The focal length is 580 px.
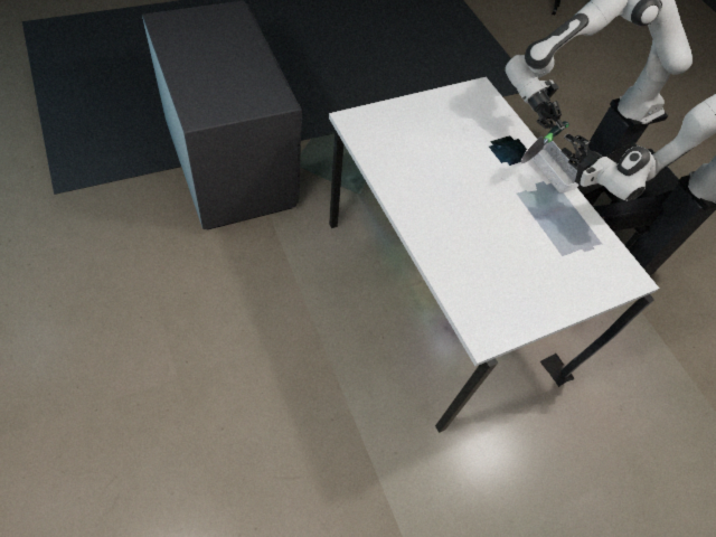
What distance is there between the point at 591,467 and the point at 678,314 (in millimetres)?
1014

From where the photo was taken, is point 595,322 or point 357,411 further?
point 595,322

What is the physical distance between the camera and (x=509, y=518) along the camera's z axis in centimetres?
234.2

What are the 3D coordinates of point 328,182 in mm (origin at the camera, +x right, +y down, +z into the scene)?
(-165, -476, 3221)

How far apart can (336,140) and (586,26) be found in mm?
1089

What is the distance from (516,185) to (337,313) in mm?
1024

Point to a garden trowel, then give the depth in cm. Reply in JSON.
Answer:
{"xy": [550, 135], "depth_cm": 223.2}

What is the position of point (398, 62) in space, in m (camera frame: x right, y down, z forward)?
(0.272, -1.375, 3.857)

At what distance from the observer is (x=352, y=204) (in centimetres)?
315.5

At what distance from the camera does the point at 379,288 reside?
9.445 feet

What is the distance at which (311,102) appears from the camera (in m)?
3.555

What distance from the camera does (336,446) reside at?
95.56 inches

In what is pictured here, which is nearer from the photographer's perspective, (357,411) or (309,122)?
(357,411)

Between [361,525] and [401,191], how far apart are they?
4.302 feet

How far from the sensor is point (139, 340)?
8.513 ft

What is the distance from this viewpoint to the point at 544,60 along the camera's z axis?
2.173m

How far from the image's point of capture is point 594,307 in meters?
2.034

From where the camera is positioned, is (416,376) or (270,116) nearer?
(270,116)
